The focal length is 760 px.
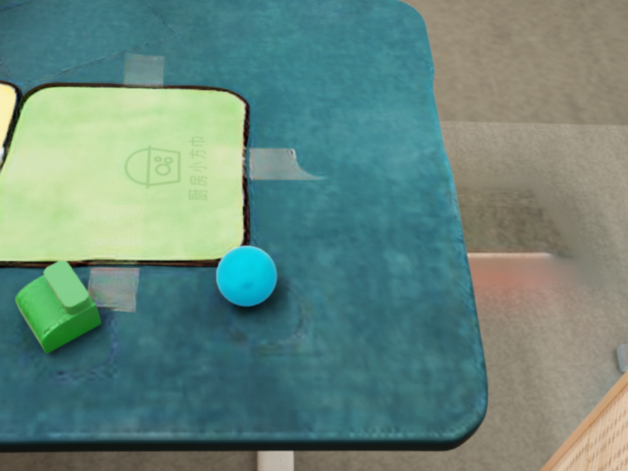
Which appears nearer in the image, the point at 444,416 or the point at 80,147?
the point at 444,416

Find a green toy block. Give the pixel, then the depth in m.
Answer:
(71, 306), 0.745 m

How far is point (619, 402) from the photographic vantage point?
0.968 metres

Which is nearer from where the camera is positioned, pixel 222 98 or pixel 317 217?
pixel 317 217

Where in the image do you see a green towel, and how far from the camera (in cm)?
(90, 157), 93.0 cm

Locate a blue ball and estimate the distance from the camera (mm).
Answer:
[248, 276], 777 mm

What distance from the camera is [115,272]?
0.836 meters

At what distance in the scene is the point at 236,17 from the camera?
1119 mm

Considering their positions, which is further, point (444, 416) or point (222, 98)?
point (222, 98)

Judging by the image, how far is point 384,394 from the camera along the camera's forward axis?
77.3 cm

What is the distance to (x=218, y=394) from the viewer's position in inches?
29.88

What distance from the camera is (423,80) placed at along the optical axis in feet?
3.496

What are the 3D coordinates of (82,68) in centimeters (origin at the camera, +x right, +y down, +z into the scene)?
(-31.3, -22.5, 102.9)

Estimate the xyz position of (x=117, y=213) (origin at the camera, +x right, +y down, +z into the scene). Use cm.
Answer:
(-22.8, -2.6, 88.2)

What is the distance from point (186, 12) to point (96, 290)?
1.603 feet

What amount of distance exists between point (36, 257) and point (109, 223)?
0.089 m

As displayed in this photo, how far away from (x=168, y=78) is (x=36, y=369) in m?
0.446

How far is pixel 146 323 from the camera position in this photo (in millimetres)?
801

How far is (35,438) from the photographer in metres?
0.719

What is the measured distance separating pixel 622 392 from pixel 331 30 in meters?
0.636
